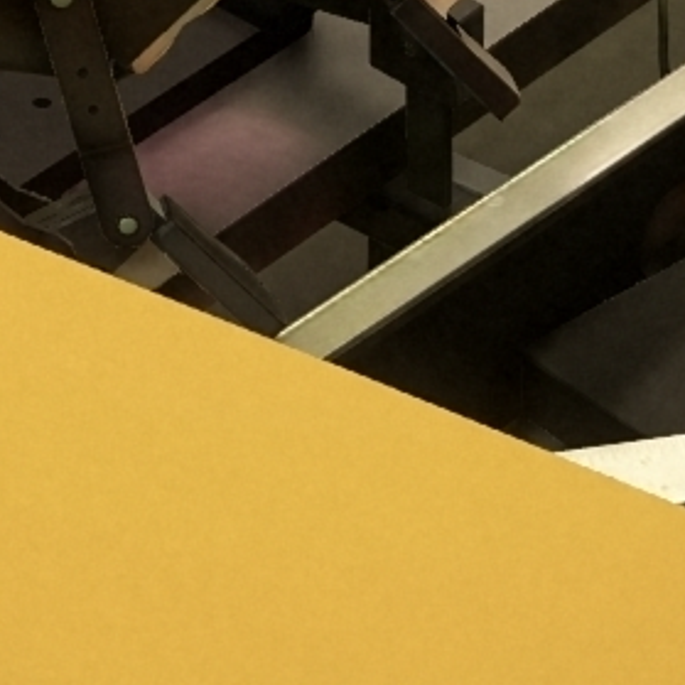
Could you work out the distance between the surface at (128, 92) and the surface at (384, 580)?
1.074 m
distance from camera to the surface at (384, 580)?
0.716 m
Give me the depth of the surface at (293, 315).
3.052 m
